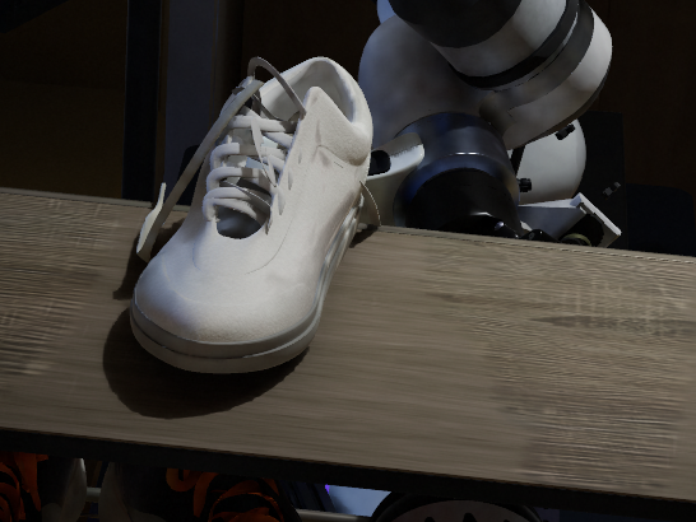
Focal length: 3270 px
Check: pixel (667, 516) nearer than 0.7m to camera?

No.

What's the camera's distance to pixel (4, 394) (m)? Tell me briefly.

1.85m from the camera.

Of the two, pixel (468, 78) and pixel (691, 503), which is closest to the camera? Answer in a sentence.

Pixel (691, 503) sits closer.

